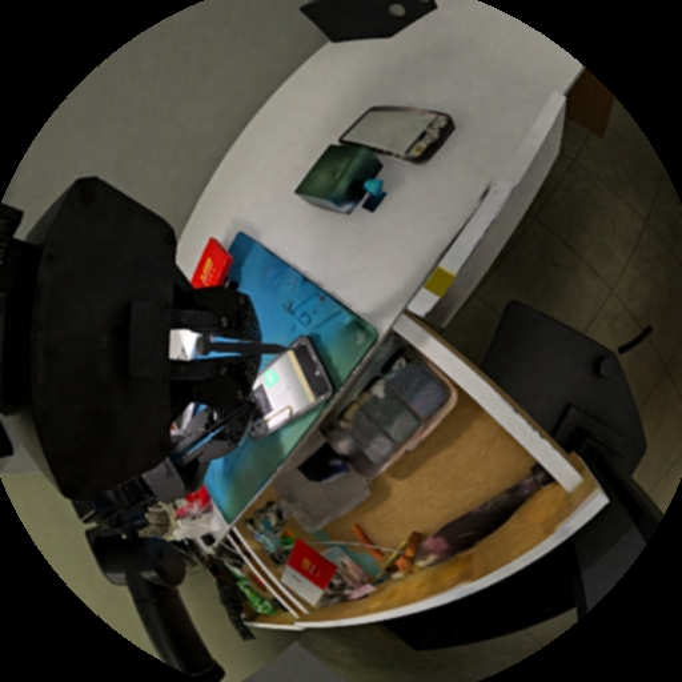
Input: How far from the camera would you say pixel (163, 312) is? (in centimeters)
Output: 6.6 centimetres
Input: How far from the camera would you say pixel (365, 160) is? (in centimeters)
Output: 20.0 centimetres
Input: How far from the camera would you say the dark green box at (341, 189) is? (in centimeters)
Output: 21.0 centimetres
